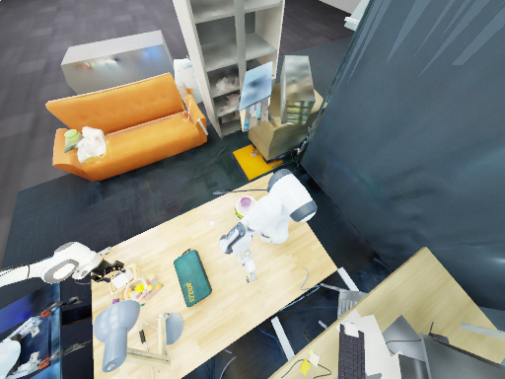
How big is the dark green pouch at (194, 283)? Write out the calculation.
Physical size ≈ 31.4 cm
Edges: (184, 252), (200, 300)
Apparent size = sqrt((200 - 184)^2 + (300 - 252)^2) = 51 px
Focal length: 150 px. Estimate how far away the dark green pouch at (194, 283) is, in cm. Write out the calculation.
Distance from the camera = focal length * physical size / apparent size = 150 * 31.4 / 51 = 92.4 cm
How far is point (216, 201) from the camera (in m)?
1.28
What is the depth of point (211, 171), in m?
2.29
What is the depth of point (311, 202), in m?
0.51
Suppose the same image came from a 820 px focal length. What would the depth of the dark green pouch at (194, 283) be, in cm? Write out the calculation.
Distance from the camera = focal length * physical size / apparent size = 820 * 31.4 / 51 = 504.9 cm
